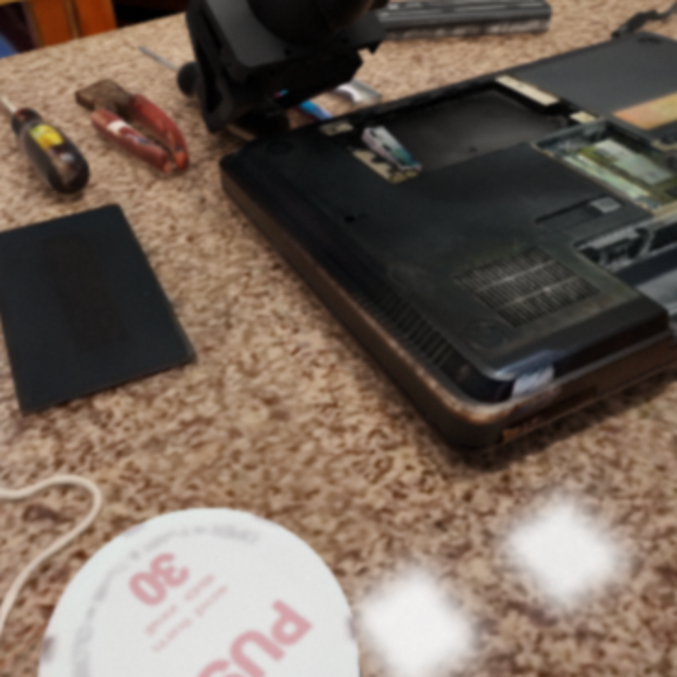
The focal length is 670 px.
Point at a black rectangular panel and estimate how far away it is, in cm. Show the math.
Pixel: (51, 303)
Endpoints: (2, 327), (157, 277)
Apparent size = sqrt((157 - 2)^2 + (327 - 277)^2) = 163 px
Physical size: about 8.0 cm
Distance from the camera = focal length * physical size / apparent size = 670 * 8.0 / 163 = 32.9 cm
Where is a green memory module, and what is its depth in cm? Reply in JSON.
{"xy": [622, 164], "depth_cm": 35.7}
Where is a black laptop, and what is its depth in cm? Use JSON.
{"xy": [533, 247], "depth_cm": 29.7}
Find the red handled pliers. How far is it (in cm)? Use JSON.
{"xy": [112, 99], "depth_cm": 48.0}
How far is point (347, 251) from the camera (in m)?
0.31
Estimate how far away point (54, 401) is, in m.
0.29
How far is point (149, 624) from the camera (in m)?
0.12
